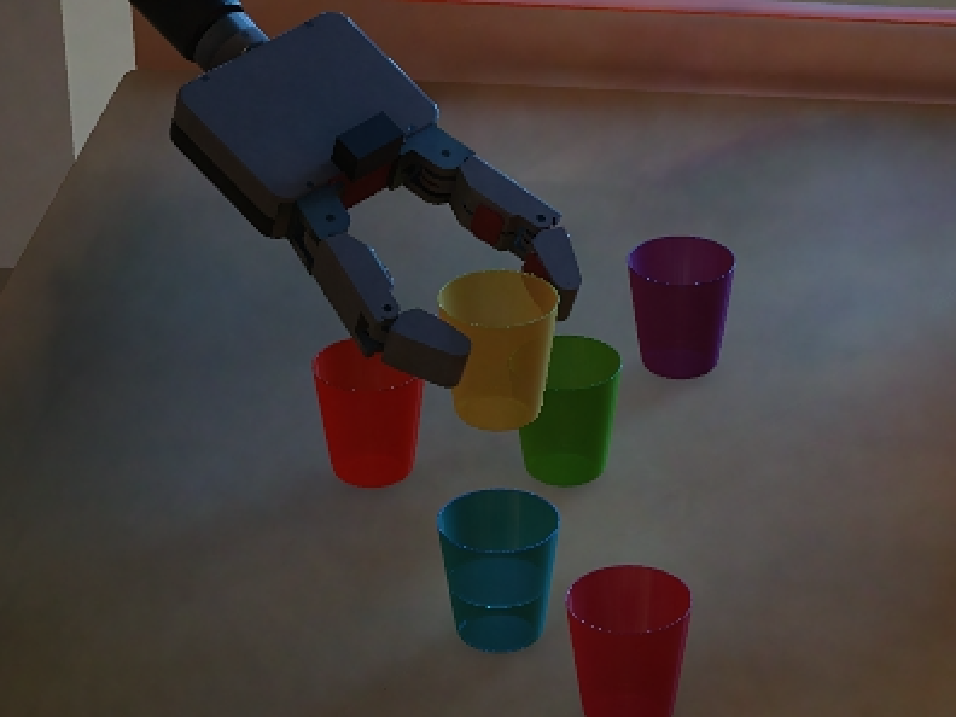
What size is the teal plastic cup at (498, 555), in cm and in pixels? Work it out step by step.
True size ≈ 10.6 cm
Edge pixels: (498, 487), (498, 651)
Apparent size = 651 − 487 = 164 px
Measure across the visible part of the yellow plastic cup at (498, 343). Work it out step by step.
True size ≈ 10.7 cm
Edge pixels: (498, 270), (498, 432)
Apparent size = 432 − 270 = 162 px
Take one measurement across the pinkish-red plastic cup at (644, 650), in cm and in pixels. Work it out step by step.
True size ≈ 6.9 cm
Edge pixels: (572, 650), (685, 650)
Apparent size = 685 − 572 = 113 px
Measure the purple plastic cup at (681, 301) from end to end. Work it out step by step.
True size ≈ 10.6 cm
Edge pixels: (681, 236), (681, 379)
Apparent size = 379 − 236 = 143 px
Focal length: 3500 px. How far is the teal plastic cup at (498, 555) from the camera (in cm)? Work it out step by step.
Distance = focal length × true size / apparent size = 3500 × 10.6 / 164 = 226.2 cm
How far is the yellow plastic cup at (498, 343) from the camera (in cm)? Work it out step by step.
Distance = focal length × true size / apparent size = 3500 × 10.7 / 162 = 231.2 cm
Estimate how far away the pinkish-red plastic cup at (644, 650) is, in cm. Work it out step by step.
Distance = focal length × true size / apparent size = 3500 × 6.9 / 113 = 213.7 cm
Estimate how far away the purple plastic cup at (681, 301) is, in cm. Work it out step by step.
Distance = focal length × true size / apparent size = 3500 × 10.6 / 143 = 259.4 cm
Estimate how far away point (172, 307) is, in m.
2.629
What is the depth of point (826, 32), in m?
2.931
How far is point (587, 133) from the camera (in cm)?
288.7
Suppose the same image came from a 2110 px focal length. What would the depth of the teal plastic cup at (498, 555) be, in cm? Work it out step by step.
Distance = focal length × true size / apparent size = 2110 × 10.6 / 164 = 136.4 cm
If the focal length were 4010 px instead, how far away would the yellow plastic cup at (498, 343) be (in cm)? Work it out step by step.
Distance = focal length × true size / apparent size = 4010 × 10.7 / 162 = 264.9 cm
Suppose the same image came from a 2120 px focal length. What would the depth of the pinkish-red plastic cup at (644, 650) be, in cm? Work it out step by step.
Distance = focal length × true size / apparent size = 2120 × 6.9 / 113 = 129.5 cm
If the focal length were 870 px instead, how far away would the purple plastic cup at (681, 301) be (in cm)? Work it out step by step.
Distance = focal length × true size / apparent size = 870 × 10.6 / 143 = 64.5 cm
